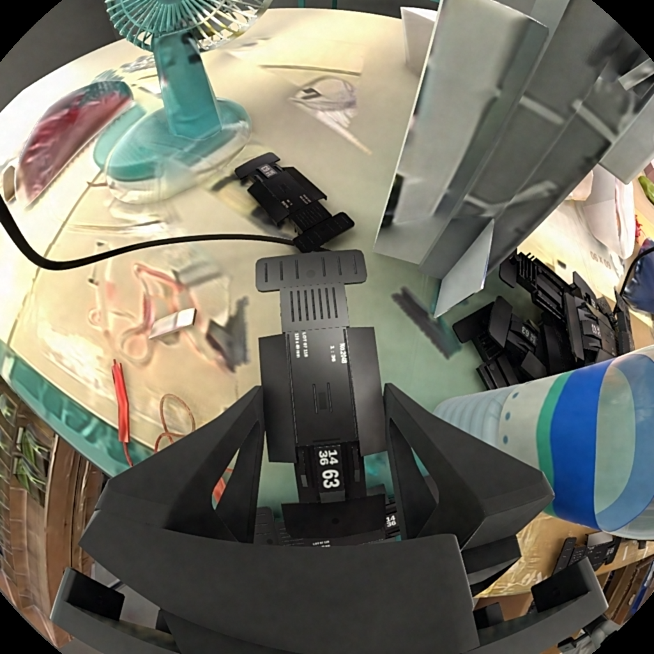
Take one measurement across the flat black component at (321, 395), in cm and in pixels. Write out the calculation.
Real size ≈ 4.9 cm
Opposite edges: (263, 401), (381, 389)
Size in the image = √((381 − 263)² + (401 − 389)²) = 119 px
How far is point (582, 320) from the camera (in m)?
0.14
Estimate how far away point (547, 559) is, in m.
0.14
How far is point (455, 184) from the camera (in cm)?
13.4
